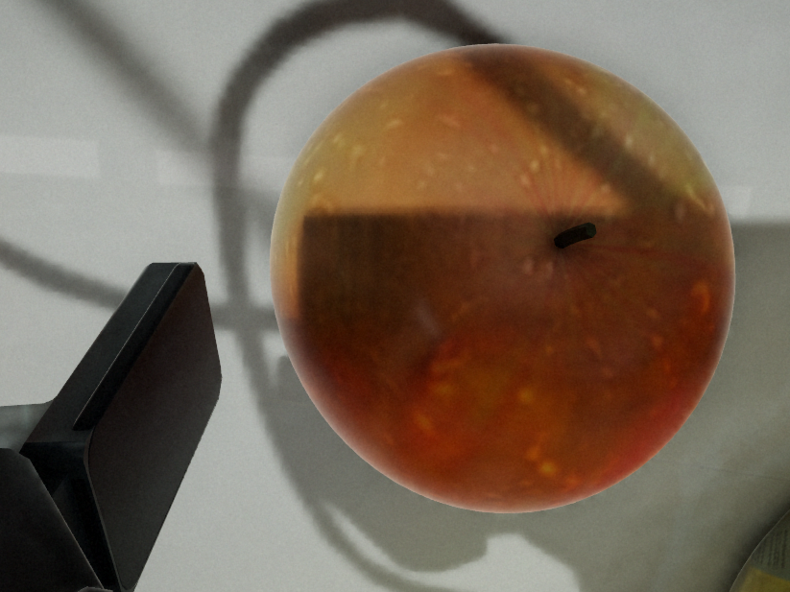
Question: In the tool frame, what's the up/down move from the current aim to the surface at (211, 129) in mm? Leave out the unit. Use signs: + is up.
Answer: 11

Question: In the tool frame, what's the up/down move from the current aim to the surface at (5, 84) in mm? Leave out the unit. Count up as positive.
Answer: 20

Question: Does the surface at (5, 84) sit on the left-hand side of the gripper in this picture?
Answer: Yes.

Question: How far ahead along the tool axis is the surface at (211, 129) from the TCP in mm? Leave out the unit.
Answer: 33

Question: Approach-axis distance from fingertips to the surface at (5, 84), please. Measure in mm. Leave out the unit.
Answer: 33

